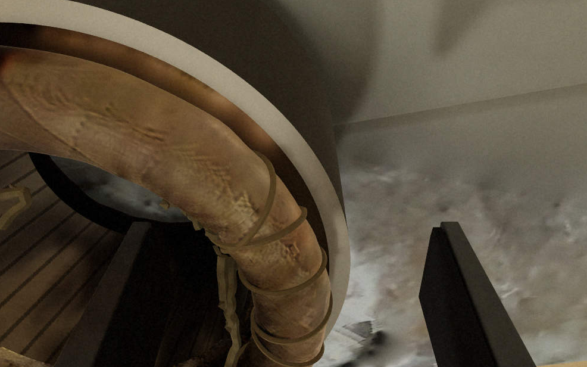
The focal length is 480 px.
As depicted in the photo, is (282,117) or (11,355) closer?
(282,117)

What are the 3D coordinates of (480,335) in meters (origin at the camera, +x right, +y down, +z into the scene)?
(0.035, 0.028, 0.088)

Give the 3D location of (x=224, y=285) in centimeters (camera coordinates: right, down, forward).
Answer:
(-1.5, 2.2, 10.3)

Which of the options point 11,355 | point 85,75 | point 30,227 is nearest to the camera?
point 85,75

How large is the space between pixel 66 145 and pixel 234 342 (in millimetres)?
64

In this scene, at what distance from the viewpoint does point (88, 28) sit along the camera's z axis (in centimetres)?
9.1

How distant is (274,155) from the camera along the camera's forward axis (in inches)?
4.11

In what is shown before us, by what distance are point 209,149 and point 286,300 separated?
38 millimetres

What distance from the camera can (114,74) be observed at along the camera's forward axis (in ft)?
0.27

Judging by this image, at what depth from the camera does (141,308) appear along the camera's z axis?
0.332ft

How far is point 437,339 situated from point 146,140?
78mm

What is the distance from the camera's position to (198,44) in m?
0.10

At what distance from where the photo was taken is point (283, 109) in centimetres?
10.3

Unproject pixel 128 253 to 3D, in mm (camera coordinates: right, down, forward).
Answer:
(-37, 16, 107)

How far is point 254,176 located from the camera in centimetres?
9.1

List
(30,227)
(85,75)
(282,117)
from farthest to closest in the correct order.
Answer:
(30,227), (282,117), (85,75)

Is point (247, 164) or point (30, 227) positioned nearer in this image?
point (247, 164)

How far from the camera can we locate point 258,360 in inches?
4.67

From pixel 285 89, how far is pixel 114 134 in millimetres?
45

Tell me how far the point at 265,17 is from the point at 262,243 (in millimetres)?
76

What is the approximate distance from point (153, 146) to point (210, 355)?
86 millimetres

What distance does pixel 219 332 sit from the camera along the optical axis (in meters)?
0.14

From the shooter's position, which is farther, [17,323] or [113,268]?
[17,323]
